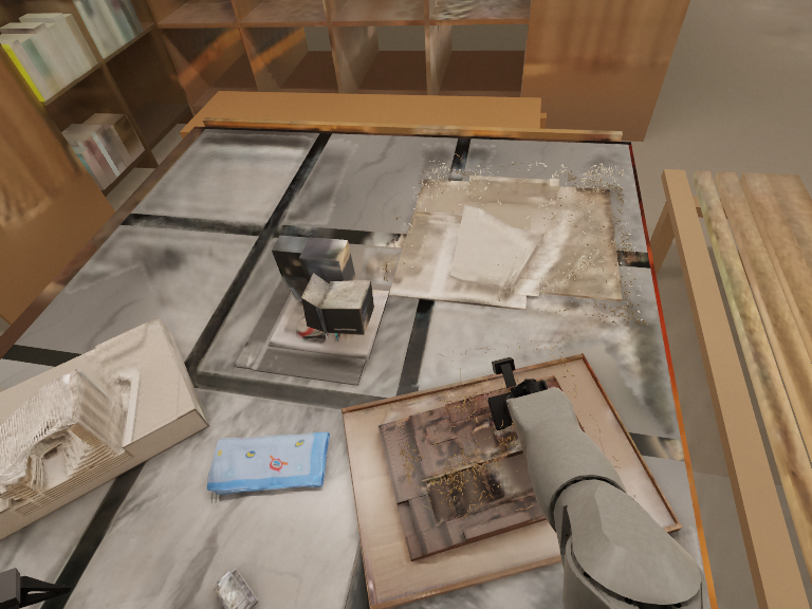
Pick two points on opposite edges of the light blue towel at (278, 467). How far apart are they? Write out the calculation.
Actual size ≈ 25.6 cm
Endpoints: (208, 472), (325, 465)
Apparent size = √((325 - 208)² + (472 - 465)²) = 117 px
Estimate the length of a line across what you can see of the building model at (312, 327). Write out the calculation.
Actual size ≈ 37.7 cm
Endpoints: (297, 377), (339, 240)
Apparent size = √((339 - 297)² + (377 - 240)²) = 143 px
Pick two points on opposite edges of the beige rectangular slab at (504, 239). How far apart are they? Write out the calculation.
Actual size ≈ 66.4 cm
Endpoints: (404, 245), (614, 234)
Apparent size = √((614 - 404)² + (245 - 234)²) = 210 px
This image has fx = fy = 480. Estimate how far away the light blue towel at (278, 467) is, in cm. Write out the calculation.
Depth = focal length × actual size / apparent size = 480 × 25.6 / 117 = 105.0 cm
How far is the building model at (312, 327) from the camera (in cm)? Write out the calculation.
Depth = focal length × actual size / apparent size = 480 × 37.7 / 143 = 126.5 cm
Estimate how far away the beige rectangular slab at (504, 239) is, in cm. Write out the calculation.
Depth = focal length × actual size / apparent size = 480 × 66.4 / 210 = 151.8 cm
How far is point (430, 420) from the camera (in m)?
1.10
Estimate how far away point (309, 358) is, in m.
1.28
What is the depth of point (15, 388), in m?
1.19
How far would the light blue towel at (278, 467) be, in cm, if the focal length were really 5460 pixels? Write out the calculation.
Depth = focal length × actual size / apparent size = 5460 × 25.6 / 117 = 1194.7 cm
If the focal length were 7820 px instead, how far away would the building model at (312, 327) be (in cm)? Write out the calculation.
Depth = focal length × actual size / apparent size = 7820 × 37.7 / 143 = 2061.6 cm
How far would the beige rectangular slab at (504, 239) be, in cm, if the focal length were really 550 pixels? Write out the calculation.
Depth = focal length × actual size / apparent size = 550 × 66.4 / 210 = 173.9 cm
